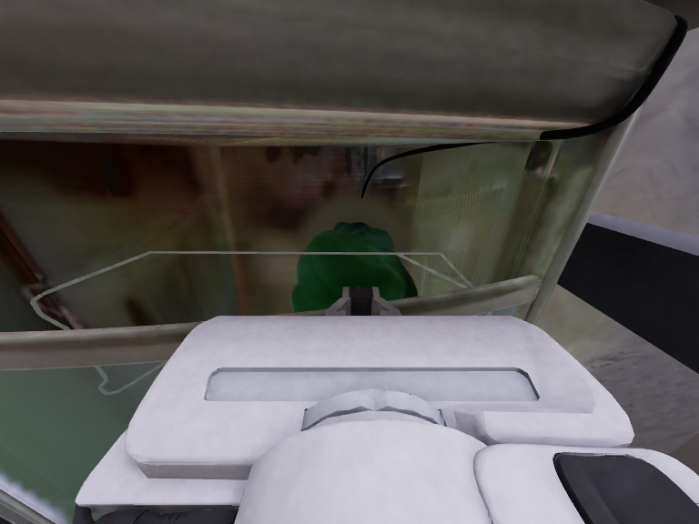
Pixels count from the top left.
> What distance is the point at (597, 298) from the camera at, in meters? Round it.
~0.42 meters
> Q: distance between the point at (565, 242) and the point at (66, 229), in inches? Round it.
~24 inches
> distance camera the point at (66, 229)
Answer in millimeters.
~316 millimeters
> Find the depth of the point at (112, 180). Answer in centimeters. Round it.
~38 centimeters
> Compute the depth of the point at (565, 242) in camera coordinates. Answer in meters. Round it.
~0.21 meters
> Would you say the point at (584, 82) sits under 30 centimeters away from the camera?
Yes
